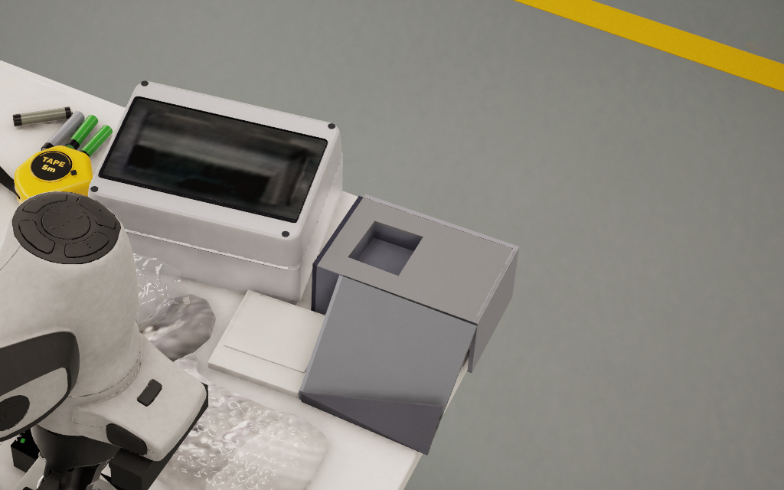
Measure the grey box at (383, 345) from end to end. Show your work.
Actual span ≈ 19.1 cm
Endpoints: (351, 423), (438, 218)
Apparent span = √((438 - 351)² + (423 - 218)²) = 223 px
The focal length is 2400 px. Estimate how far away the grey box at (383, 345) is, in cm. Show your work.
Distance from the camera = focal length × actual span / apparent span = 2400 × 19.1 / 223 = 205.6 cm
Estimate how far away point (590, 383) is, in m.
2.88
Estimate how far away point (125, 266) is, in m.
1.56
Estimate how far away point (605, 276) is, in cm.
298.6
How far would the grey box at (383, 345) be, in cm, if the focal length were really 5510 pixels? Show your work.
Distance from the camera = focal length × actual span / apparent span = 5510 × 19.1 / 223 = 471.9 cm
